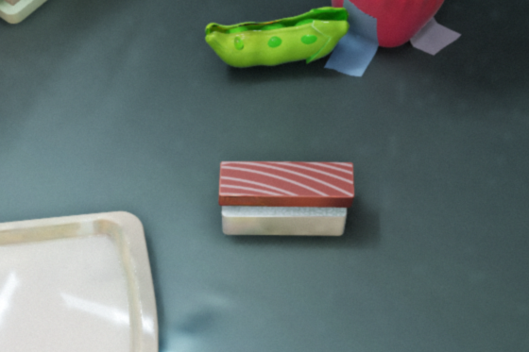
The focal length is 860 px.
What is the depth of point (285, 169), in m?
0.485
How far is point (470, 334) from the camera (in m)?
0.460
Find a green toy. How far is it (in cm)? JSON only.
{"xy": [316, 38], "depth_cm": 54.0}
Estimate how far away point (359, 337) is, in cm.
46.6
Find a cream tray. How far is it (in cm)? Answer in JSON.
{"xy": [18, 339], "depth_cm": 48.6}
